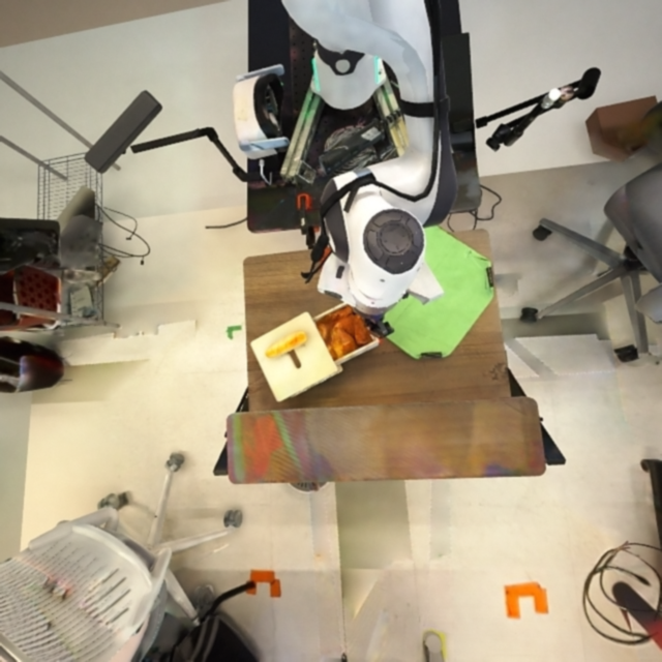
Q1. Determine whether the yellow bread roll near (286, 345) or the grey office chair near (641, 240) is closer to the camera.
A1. The yellow bread roll

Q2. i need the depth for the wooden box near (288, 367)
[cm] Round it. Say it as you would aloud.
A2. Seventy-three centimetres

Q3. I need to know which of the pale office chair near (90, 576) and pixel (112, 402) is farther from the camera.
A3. Pixel (112, 402)

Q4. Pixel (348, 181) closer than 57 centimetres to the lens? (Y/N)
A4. Y

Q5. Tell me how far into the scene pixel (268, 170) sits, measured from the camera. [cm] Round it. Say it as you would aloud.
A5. Ninety-two centimetres

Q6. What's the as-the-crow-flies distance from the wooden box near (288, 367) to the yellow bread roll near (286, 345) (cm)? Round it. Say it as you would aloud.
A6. Five centimetres

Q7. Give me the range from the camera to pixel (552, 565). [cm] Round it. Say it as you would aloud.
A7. One hundred thirty-two centimetres

